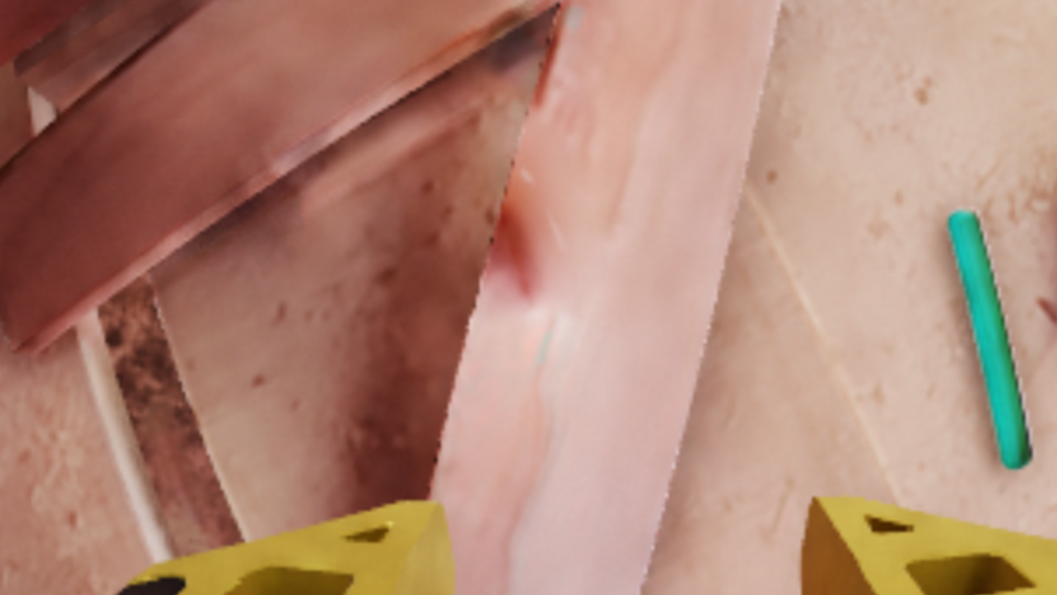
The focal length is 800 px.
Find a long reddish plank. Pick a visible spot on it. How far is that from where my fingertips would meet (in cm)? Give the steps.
Where the fingertips would meet: at (628, 528), depth ≈ 9.1 cm
Long reddish plank: at (540, 484), depth ≈ 20.1 cm
Forward = object depth − fingertip depth = 20.1 − 9.1 = 11.0 cm
Right of the fingertips ≈ -2.2 cm
Down from the fingertips ≈ 3.6 cm
Straight-line distance = √(forward² + right² + down²) = √(11.0² + (-2.2)² + 3.6²) = 11.8 cm
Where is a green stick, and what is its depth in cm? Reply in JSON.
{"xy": [1002, 414], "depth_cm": 23.7}
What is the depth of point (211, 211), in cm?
20.7
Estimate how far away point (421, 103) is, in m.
0.25
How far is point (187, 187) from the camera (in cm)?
20.5
